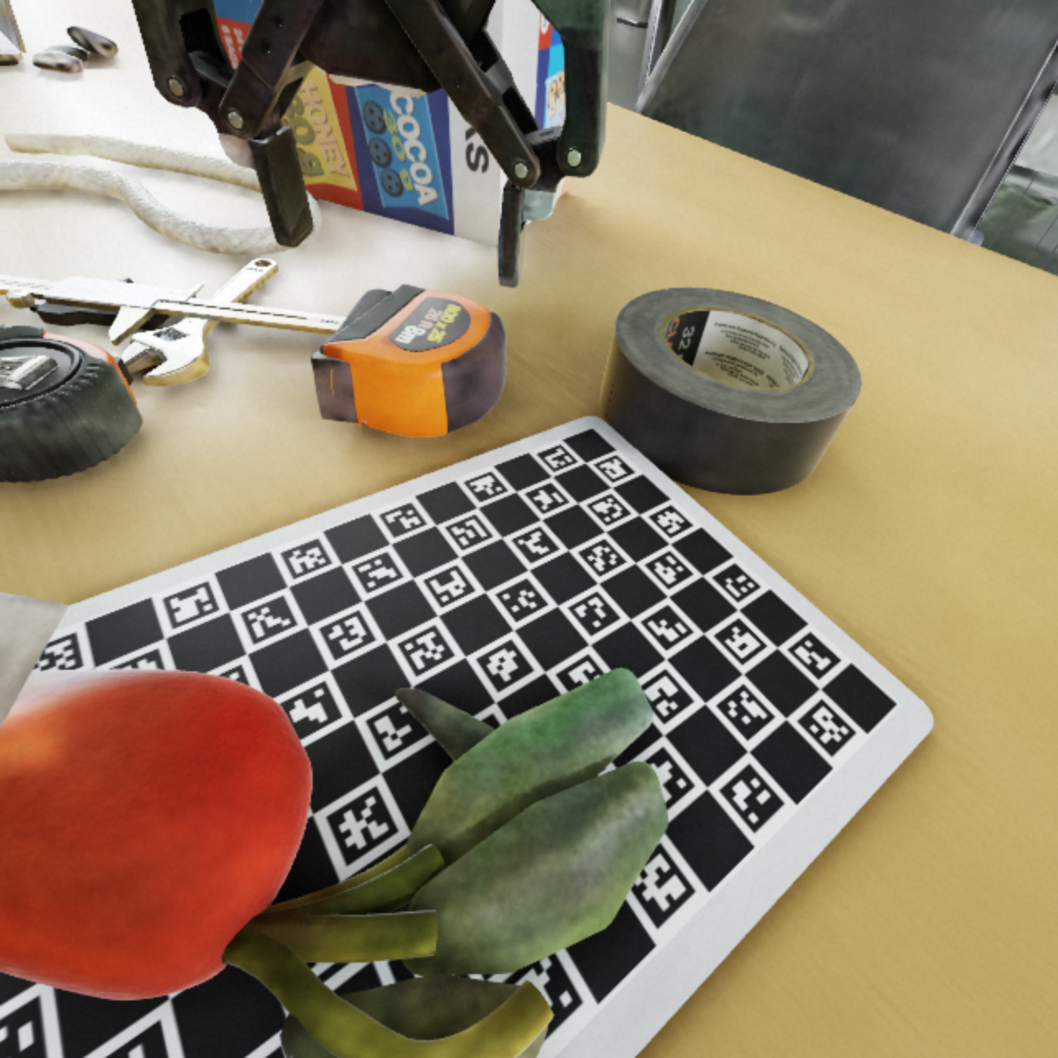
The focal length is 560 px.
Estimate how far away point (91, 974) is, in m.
0.09
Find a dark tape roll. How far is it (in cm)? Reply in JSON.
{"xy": [739, 369], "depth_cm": 33.0}
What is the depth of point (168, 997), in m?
0.13
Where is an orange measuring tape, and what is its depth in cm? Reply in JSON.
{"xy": [412, 384], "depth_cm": 24.2}
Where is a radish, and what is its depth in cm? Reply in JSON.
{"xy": [83, 774], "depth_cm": 9.5}
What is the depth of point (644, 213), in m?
0.53
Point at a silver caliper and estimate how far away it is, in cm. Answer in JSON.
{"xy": [137, 305], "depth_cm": 30.5}
